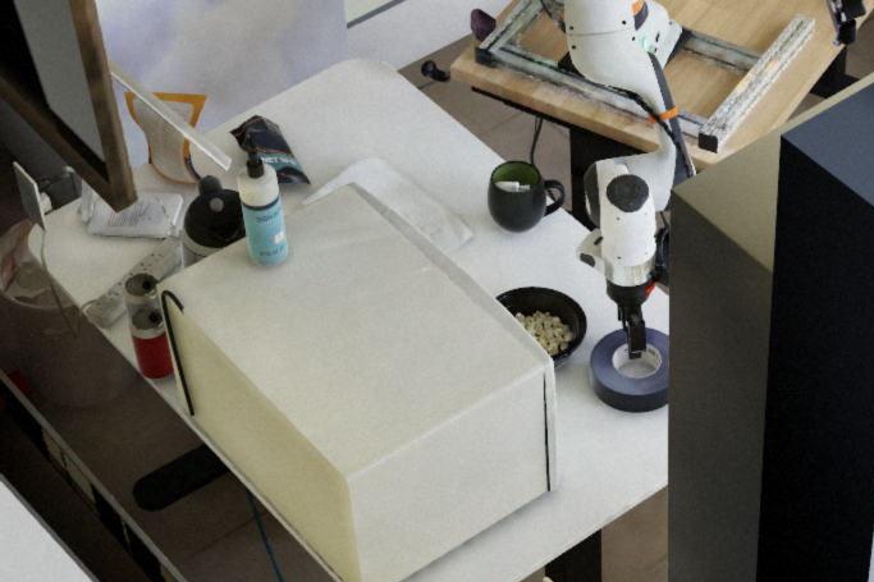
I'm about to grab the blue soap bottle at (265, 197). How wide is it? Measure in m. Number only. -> 0.06
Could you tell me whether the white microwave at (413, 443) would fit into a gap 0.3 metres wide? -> no
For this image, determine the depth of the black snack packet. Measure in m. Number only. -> 4.24
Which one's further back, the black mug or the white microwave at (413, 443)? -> black mug
